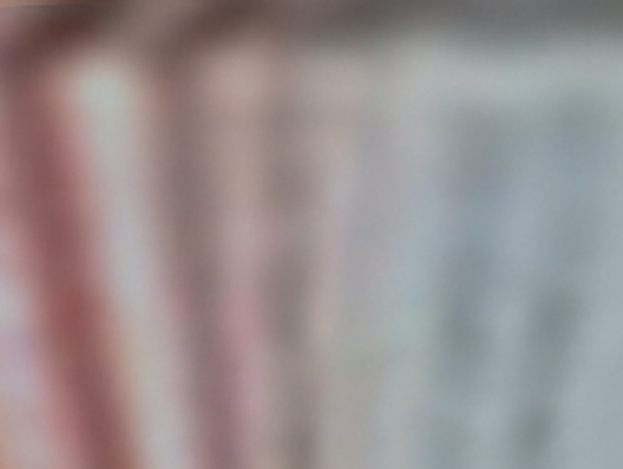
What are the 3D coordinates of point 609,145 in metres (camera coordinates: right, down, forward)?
(0.008, -0.002, 0.039)

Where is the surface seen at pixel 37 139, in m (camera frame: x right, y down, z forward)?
(-0.007, -0.002, 0.039)

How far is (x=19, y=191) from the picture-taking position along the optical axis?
4.0 centimetres

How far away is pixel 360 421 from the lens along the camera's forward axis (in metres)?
0.047

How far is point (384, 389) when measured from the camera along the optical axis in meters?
0.046

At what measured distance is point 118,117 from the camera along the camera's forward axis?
0.038 metres

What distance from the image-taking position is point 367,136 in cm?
3.9

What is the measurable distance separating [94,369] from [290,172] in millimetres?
10

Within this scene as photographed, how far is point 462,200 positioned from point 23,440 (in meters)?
0.017

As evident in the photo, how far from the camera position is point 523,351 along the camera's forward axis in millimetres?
45

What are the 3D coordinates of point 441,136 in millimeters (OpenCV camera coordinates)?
(3, -3, 39)

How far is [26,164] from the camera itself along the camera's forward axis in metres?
0.040

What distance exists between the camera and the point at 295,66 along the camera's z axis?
0.037 m

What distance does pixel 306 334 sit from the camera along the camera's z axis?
4.4 cm
